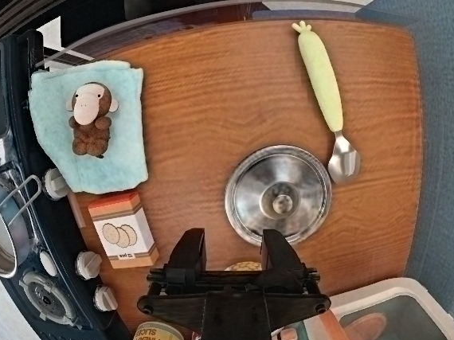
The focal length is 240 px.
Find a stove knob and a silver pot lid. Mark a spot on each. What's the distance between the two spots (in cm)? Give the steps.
Stove knob: at (89, 260), depth ~ 21.4 cm
Silver pot lid: at (282, 197), depth ~ 19.7 cm
Gap across the image ~ 20.6 cm
Depth gap = 21.4 - 19.7 = 1.7 cm
Total distance = sqrt(gap across the image**2 + depth gap**2) = sqrt(20.6**2 + 1.7**2) = 20.7 cm
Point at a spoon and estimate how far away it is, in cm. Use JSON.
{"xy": [340, 160], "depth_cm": 18.8}
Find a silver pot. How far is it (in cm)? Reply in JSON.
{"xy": [1, 244], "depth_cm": 17.1}
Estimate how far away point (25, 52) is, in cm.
14.1
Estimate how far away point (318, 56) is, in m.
0.16
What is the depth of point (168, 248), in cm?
22.8
